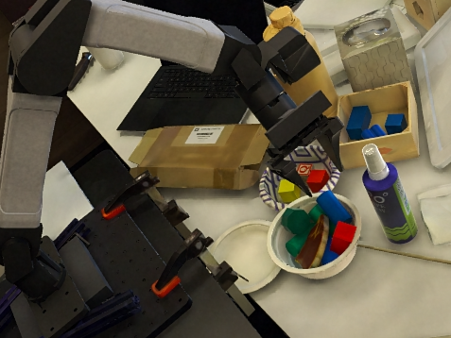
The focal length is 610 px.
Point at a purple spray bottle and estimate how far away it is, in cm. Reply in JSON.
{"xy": [399, 221], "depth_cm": 90.1}
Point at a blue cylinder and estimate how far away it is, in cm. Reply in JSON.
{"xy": [340, 215], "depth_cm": 94.3}
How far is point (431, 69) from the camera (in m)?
1.132
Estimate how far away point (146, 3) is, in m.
1.518
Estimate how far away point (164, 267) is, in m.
0.896
